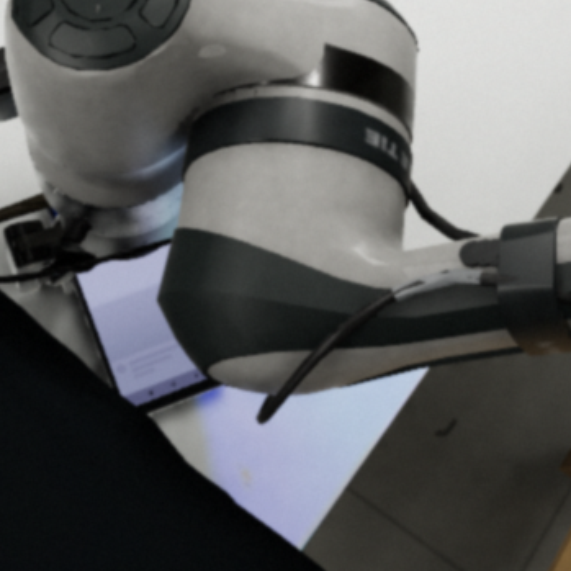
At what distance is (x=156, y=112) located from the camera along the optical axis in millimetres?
423

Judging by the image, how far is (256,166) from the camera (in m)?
0.421

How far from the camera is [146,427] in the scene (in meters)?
0.451

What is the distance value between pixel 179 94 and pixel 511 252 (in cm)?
14.3

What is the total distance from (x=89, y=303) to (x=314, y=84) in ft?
1.106

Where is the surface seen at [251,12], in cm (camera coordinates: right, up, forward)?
(-1.3, 10.7, 41.6)

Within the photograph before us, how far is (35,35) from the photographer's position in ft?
1.299

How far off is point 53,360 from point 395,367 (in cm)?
14.3

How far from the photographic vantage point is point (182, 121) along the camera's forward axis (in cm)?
45.0

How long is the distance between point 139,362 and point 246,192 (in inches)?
12.47

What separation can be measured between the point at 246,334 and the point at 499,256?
98 millimetres

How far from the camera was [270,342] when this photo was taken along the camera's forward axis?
409mm

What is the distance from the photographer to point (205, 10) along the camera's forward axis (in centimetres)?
40.2

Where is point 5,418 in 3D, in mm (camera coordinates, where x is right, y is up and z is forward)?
(-104, -49, 397)

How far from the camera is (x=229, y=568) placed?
1.346 ft

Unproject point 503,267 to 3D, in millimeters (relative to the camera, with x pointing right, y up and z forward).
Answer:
(76, 7, 385)

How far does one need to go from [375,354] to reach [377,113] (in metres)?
0.098

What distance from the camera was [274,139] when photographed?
1.379 feet
